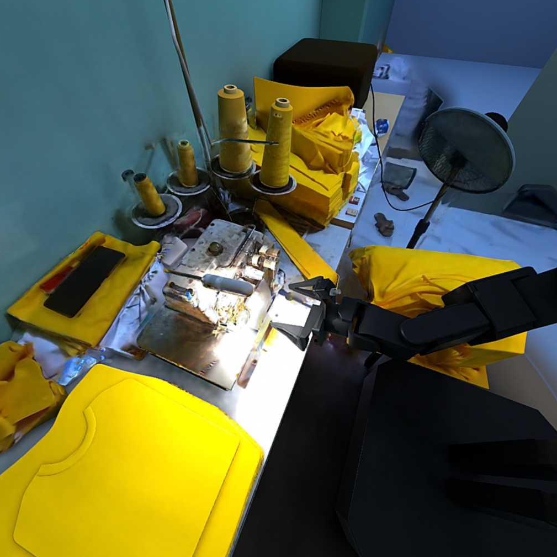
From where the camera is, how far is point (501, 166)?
0.769 meters

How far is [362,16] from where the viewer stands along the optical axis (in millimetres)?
1334

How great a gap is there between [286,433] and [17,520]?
2.898ft

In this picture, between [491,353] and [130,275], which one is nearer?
[130,275]

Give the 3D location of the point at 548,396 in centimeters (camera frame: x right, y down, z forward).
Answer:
(121.5, 52.8, 115.5)

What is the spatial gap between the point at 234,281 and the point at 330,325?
20.0 centimetres

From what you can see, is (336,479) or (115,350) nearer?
(115,350)

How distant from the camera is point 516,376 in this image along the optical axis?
120.6 cm

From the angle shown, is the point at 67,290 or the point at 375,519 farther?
the point at 375,519

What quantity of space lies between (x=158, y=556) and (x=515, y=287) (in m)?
0.690

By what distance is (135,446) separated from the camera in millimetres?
421

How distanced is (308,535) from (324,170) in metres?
1.226

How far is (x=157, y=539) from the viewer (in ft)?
1.185

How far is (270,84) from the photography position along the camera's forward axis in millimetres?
779

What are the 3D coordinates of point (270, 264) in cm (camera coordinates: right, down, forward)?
(-1.5, -2.7, 47.9)

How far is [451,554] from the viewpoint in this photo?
2.318 feet

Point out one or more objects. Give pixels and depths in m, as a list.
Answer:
- black phone (66, 295): 0.514 m
- thread stand (171, 184): 0.683 m
- yellow cloth (84, 332): 0.488 m
- yellow garment (128, 476): 0.399 m
- sewing machine component (262, 296): 0.559 m

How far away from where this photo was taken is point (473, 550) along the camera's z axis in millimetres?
711
